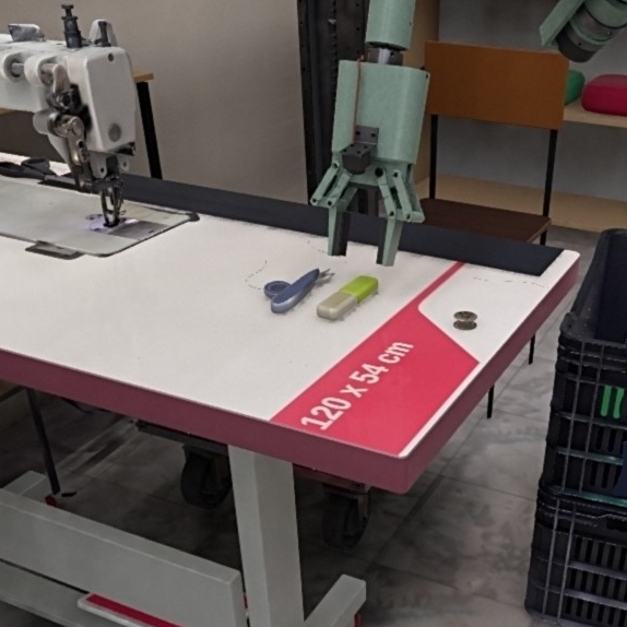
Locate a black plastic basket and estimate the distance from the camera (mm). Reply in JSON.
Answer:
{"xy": [575, 447], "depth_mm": 1368}

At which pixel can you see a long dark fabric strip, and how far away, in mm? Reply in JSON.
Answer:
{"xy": [290, 221], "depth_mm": 1218}

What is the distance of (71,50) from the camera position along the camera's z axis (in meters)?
1.10

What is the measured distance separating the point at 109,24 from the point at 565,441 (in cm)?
89.8

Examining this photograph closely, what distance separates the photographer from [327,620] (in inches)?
55.35

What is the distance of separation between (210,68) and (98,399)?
2133mm

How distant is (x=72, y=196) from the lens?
134.4 centimetres

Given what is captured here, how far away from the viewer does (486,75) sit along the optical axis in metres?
2.26

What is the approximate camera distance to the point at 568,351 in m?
1.31

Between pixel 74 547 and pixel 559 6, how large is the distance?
103.0cm

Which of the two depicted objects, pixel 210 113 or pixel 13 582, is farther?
pixel 210 113

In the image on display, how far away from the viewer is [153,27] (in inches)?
101.29

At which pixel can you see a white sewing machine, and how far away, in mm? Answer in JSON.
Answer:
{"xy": [36, 80], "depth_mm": 1087}

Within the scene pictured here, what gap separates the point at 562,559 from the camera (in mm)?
1466

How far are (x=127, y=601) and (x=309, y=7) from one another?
114.0 centimetres

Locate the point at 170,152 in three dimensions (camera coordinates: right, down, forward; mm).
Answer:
(-406, -458, 2710)

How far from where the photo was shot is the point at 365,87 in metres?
0.94

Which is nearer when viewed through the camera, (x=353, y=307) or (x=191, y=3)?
(x=353, y=307)

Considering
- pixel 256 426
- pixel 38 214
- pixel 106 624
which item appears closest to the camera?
pixel 256 426

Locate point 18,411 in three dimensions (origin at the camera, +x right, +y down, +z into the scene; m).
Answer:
(-0.759, 0.270, 2.329)
